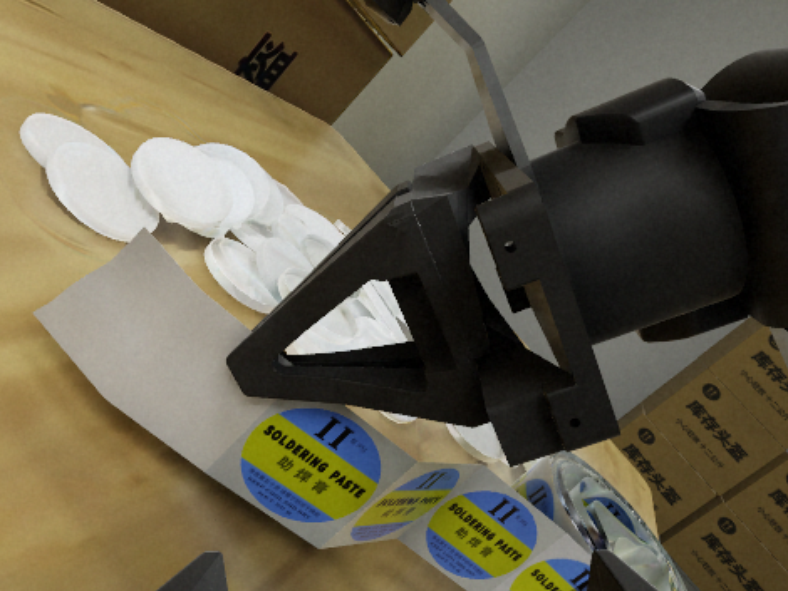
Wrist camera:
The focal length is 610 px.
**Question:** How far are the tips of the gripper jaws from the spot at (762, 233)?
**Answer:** 11.2 centimeters

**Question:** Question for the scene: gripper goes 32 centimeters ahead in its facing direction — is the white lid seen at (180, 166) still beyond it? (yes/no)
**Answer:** no

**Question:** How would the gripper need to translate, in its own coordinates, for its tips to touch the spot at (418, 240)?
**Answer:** right by 0.2 centimeters, up by 4.0 centimeters, forward by 6.9 centimeters

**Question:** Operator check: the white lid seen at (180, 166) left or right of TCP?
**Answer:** left

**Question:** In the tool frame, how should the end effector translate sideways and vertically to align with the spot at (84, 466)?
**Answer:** left by 9.9 centimeters, down by 3.3 centimeters

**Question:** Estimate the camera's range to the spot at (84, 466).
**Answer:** 18.6 centimeters

